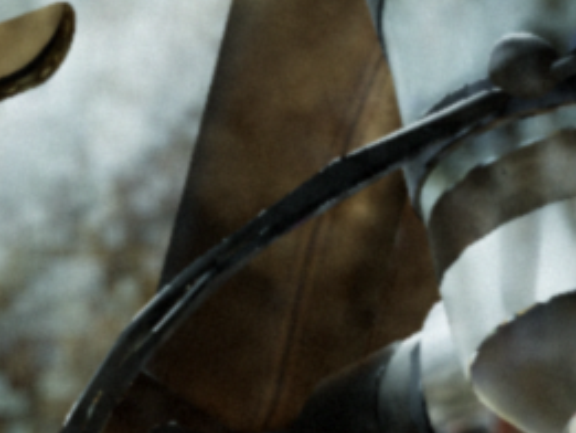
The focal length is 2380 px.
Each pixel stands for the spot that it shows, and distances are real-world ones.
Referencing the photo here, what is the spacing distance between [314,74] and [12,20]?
158 millimetres

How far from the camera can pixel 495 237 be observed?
63.4cm

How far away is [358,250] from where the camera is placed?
96.8 centimetres

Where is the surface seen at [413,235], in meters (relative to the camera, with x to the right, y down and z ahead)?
(0.048, 0.007, 0.915)

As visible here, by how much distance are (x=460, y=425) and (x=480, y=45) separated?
0.144 m

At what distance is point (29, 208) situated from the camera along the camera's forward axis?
877 mm

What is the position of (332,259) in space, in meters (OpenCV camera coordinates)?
(0.018, 0.017, 0.962)

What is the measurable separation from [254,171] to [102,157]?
77mm

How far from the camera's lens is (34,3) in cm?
81.6

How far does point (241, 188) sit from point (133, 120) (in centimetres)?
7.0

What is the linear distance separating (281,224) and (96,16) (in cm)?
23.2

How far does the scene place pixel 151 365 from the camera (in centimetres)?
101.6

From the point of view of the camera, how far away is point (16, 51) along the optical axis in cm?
83.8

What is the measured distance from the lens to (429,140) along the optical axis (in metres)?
0.637

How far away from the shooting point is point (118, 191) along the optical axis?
92.7 cm

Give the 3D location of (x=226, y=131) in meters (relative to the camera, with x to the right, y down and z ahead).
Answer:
(-0.025, -0.034, 0.959)

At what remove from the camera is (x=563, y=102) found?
629mm
